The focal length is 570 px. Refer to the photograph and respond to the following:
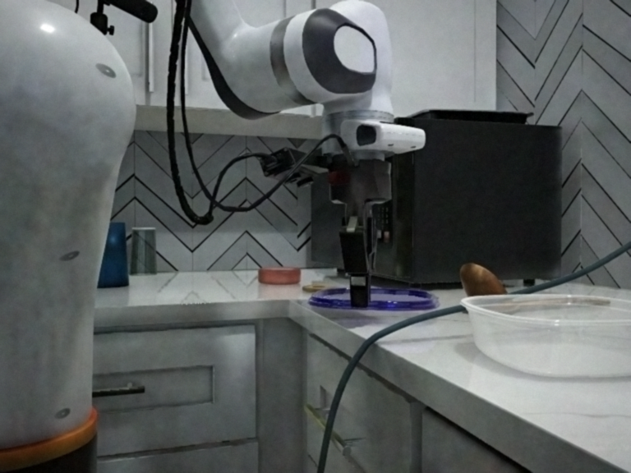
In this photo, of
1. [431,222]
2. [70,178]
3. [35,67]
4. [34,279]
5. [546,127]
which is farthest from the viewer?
[546,127]

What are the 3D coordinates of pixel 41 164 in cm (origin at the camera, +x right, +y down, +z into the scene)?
(-12.6, -3.3, 26.1)

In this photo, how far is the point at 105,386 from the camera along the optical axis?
882 millimetres

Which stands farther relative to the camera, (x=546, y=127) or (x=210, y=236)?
(x=210, y=236)

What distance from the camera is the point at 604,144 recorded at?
111.6cm

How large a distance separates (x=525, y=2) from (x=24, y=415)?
138.5 centimetres

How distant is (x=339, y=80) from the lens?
0.586 meters

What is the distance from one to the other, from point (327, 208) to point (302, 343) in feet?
1.600

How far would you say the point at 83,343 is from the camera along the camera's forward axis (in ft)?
1.154

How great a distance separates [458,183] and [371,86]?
1.625 ft

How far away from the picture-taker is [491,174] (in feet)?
3.615

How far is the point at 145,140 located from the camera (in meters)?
1.483

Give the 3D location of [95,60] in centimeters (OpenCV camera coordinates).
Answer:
(-10.5, -8.4, 27.2)

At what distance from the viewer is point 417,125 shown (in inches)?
41.28

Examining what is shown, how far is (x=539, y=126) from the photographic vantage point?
1.135 metres

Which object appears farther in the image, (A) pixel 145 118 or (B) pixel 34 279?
(A) pixel 145 118

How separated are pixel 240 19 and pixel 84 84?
0.422 metres
